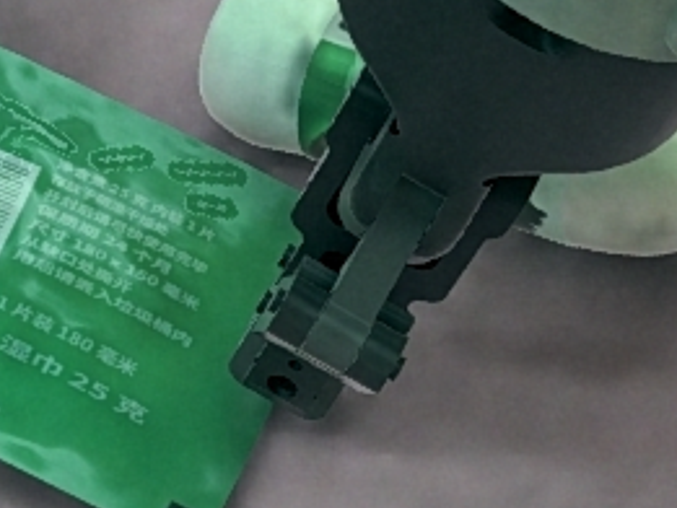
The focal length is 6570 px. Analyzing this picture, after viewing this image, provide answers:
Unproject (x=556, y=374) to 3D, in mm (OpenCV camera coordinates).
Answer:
(44, 24, 1329)

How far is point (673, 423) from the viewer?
131.9cm

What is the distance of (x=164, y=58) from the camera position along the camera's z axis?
139.5 centimetres

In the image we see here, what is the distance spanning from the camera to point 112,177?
4.406ft

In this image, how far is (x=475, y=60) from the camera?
1.185 meters

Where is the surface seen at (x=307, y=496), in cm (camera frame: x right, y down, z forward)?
(-0.6, 4.8, 131.1)

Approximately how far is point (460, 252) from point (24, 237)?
0.372 feet

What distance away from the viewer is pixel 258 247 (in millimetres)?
1346

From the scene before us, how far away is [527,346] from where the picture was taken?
1335 millimetres

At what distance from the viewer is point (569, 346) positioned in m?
1.334

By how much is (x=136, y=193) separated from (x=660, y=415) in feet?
0.384

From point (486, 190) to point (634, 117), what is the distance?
0.034 m

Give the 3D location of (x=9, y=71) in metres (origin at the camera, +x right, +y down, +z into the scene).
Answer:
(-0.068, -0.038, 1.350)

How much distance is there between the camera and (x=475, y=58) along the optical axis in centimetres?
118.5

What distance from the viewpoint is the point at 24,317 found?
131.4 cm
